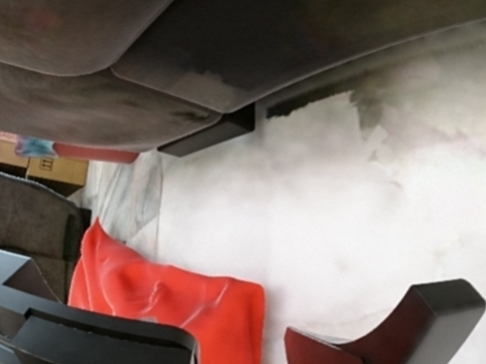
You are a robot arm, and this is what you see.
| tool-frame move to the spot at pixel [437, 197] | 18.2 cm right, then 5.1 cm up, then 7.8 cm forward |
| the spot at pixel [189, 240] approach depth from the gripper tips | 27.4 cm |
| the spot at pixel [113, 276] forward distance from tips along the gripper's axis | 22.4 cm |
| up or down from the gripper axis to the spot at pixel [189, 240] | down |
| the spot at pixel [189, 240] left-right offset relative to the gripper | 6.9 cm left |
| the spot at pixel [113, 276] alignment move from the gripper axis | 19.4 cm left, then 15.9 cm down |
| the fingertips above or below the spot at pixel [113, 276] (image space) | below |
